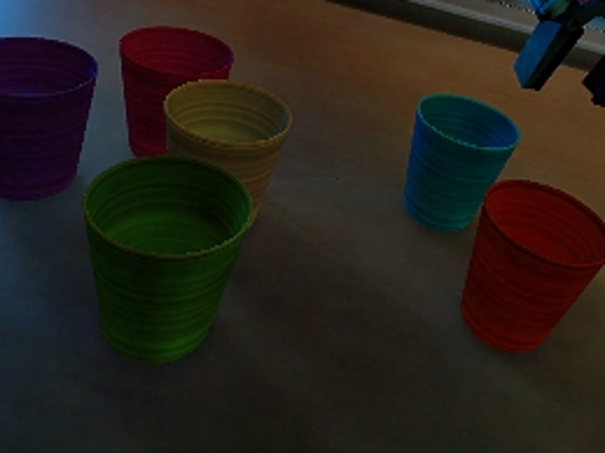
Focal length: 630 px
the orange-red plastic cup at (536, 288) range from camera (cm): 34.3
depth at the purple plastic cup at (26, 99) (cm): 36.0
distance from camera to the green plastic cup at (178, 258) (cm): 28.4
dist the orange-red plastic cup at (536, 288) to the purple plastic cup at (26, 99) (cm): 29.9
the teal-blue plastic cup at (442, 185) depth (cm): 43.7
distant one of the surface at (379, 405), the surface at (82, 29): surface at (82, 29)
the surface at (311, 244) depth (cm): 43.4
estimated depth of the surface at (498, 391) (cm): 36.6
